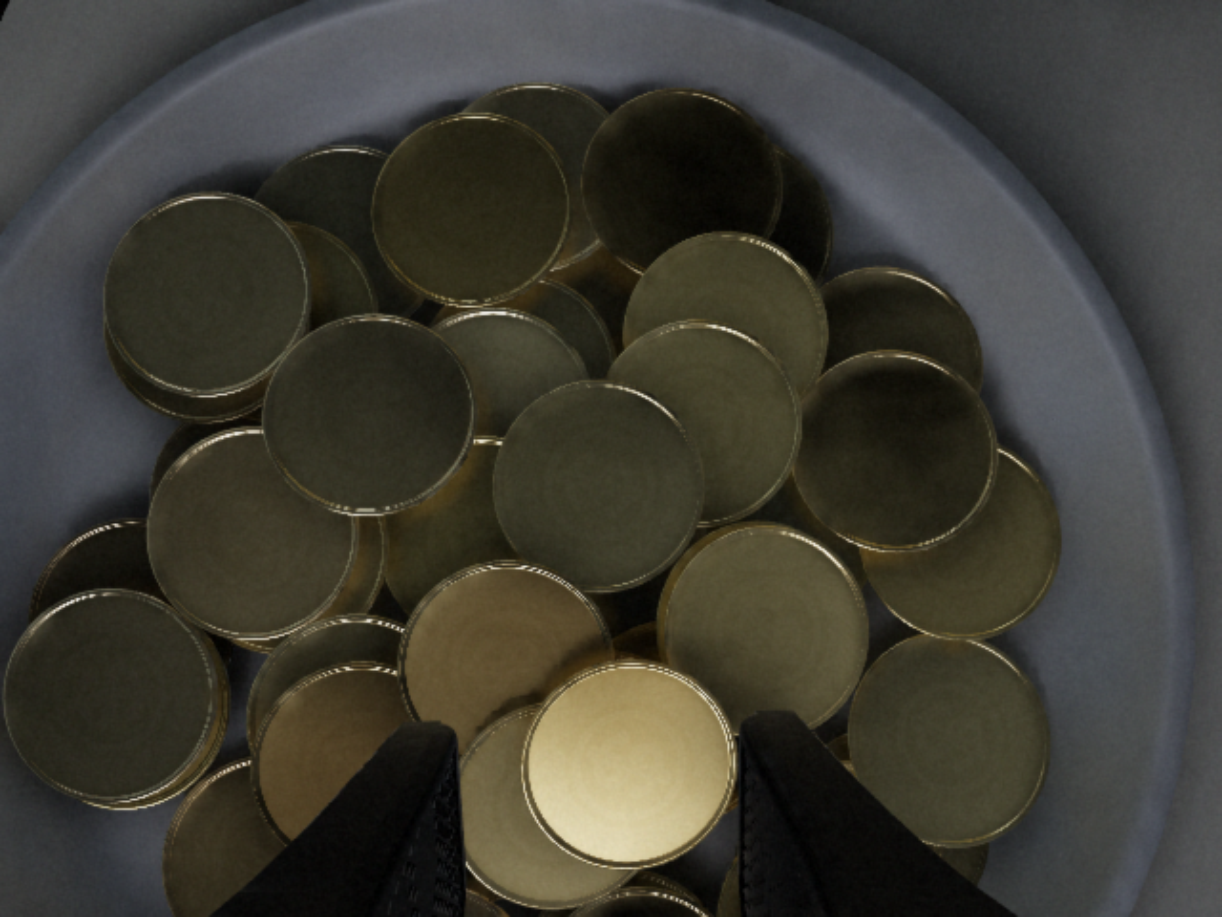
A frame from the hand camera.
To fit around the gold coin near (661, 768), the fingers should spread 3.4 centimeters.
